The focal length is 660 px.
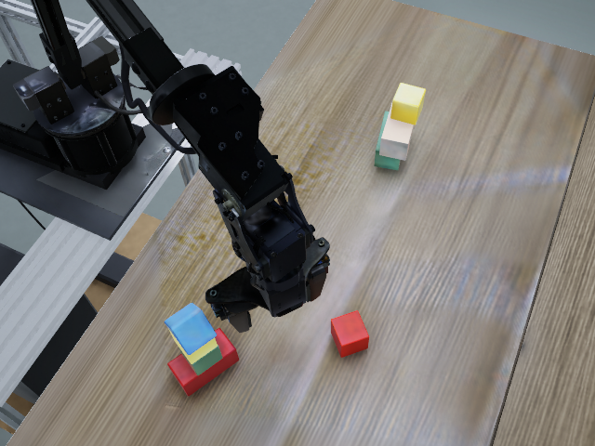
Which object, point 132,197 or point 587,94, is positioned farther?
point 587,94

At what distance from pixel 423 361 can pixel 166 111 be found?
372 millimetres

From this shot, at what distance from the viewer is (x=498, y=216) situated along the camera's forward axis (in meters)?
0.73

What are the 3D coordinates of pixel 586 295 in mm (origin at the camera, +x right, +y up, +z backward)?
(230, -58, -533)

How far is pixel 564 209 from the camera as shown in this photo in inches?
22.70

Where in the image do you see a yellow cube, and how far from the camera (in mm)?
(408, 95), 714 mm

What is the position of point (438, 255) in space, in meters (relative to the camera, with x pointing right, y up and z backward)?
(0.151, -0.035, -0.710)

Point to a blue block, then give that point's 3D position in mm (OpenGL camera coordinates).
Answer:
(197, 332), at (-85, -93, -563)

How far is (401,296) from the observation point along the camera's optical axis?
2.251ft

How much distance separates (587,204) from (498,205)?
0.542 ft

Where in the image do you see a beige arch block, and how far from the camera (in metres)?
[397,135], 0.725 metres

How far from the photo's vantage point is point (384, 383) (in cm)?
63.8

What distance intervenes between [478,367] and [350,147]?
29.8 cm

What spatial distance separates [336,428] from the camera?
61.6cm

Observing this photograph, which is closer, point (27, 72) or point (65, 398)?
point (65, 398)

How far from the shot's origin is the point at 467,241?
719 mm

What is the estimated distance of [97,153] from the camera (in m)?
0.73

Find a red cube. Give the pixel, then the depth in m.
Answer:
[347,336], 0.632 m

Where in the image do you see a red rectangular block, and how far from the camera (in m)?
(220,366), 0.635 m

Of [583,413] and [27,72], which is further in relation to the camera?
[27,72]

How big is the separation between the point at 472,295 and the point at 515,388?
0.644 feet

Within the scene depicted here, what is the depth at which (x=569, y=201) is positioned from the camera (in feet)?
1.91
